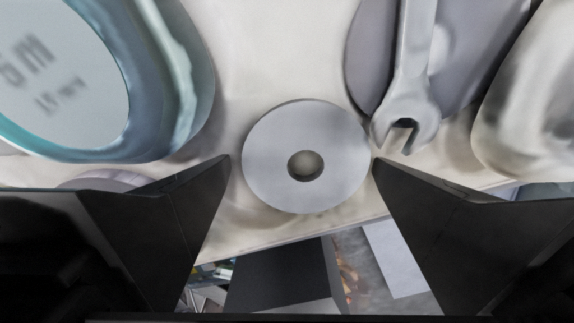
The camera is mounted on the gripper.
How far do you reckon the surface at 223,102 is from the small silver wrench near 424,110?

9.6 cm

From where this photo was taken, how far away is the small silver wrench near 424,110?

8.1 cm

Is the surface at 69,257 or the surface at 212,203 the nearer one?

the surface at 69,257

